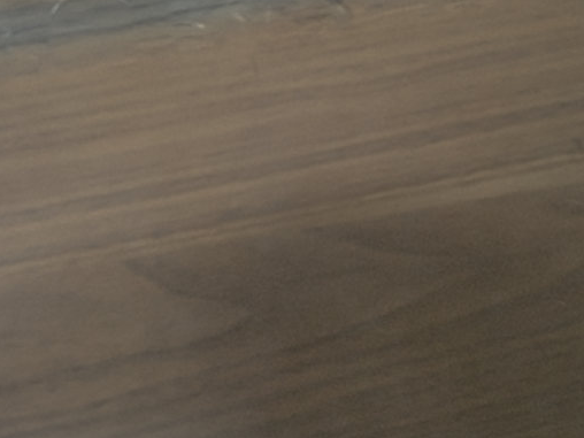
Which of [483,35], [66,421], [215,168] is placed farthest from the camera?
[483,35]

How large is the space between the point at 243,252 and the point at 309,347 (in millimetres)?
35

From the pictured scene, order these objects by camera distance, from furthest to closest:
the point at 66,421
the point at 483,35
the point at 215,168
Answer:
1. the point at 483,35
2. the point at 215,168
3. the point at 66,421

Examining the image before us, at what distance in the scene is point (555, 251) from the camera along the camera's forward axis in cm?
27.6

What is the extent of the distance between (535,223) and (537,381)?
0.159 ft

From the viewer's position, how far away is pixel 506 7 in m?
0.293

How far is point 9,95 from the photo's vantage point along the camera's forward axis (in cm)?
26.6

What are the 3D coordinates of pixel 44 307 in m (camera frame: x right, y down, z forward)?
(-0.072, 0.026, 0.253)

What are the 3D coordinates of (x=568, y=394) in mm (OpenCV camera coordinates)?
(82, 52, 266)

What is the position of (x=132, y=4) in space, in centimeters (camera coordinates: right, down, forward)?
(-5.1, -6.9, 27.8)

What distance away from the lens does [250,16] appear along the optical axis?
0.282 metres

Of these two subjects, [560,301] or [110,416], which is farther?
[560,301]

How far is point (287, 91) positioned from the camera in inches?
10.92

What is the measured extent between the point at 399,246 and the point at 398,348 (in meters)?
0.031

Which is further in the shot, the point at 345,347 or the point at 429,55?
the point at 429,55

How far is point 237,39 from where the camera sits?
0.279m

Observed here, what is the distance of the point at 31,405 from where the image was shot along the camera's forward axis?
0.247m

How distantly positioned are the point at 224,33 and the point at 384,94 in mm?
55

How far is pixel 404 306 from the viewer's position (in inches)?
10.49

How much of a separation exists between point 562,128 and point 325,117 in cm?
7.7

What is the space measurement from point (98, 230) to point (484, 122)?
0.415 ft

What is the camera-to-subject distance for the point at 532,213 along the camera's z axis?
0.278 metres

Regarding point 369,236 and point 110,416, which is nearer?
point 110,416
